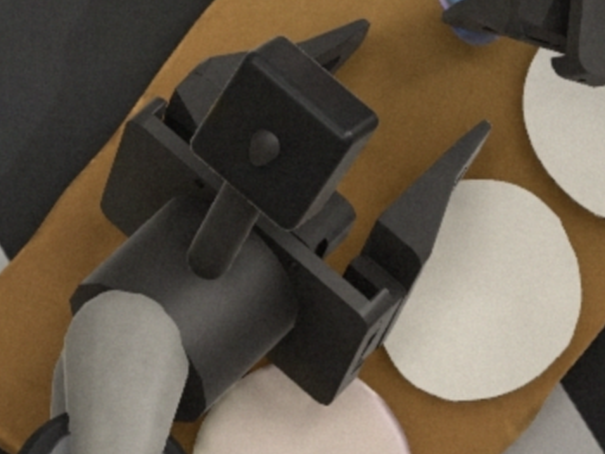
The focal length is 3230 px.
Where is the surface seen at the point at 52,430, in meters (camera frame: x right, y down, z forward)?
(-0.075, 0.061, 0.969)

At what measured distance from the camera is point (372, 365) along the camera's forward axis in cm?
108.8

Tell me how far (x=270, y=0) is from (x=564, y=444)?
183 millimetres

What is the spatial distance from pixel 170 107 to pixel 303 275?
0.241 ft

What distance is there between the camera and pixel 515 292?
1.086 m

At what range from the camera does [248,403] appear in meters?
1.084

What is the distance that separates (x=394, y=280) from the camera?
3.387 feet

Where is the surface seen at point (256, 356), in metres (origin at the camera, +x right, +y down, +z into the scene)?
(-0.014, 0.041, 1.019)

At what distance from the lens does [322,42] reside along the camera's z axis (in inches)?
41.89

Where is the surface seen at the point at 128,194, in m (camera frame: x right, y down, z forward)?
(-0.057, -0.011, 1.051)

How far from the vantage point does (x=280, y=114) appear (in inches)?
37.25

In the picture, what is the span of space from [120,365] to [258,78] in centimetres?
9.9

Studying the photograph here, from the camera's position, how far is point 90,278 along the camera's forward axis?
39.74 inches

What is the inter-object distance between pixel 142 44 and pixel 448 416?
168 mm

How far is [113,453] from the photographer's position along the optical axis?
3.117ft

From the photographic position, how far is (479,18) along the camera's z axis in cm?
101.3
